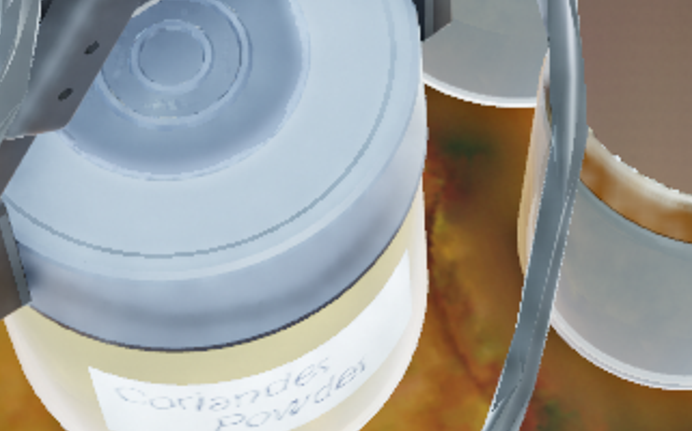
- Can you tell me which is farther away, point <602, 192> or point <242, 167>? Answer in a sentence.
- Point <602, 192>, it's more distant.
- Let me know the depth of point <54, 149>. Tell me briefly.
- 18.0 inches, roughly.
- From this vantage point, how far off is point <87, 158>? Tell me briefly.
- Maybe 18.0 inches.
- If you measured straight from point <335, 244> to point <242, 167> with a ruler, what would you get? Answer in a sentence.
- My estimate is 0.7 inches.
- distance point <602, 192> and point <72, 167>
Tell me briefly.
- roughly 6.1 inches
- Estimate the distance from the camera to point <335, 244>. Answer in a sentence.
- Point <335, 244> sits about 18.0 inches away.
- What's the as-the-crow-flies distance from point <54, 149> to point <87, 158>? Tell me briefly.
- Around 0.2 inches, point to point.
